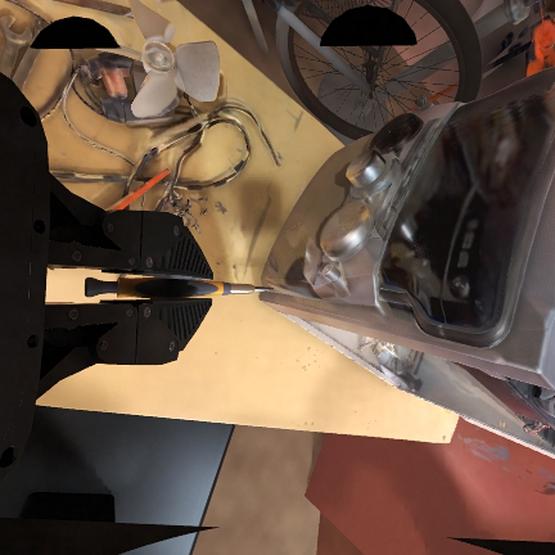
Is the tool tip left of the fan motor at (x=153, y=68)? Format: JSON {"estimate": false}
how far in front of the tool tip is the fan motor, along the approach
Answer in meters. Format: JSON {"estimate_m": 0.091}
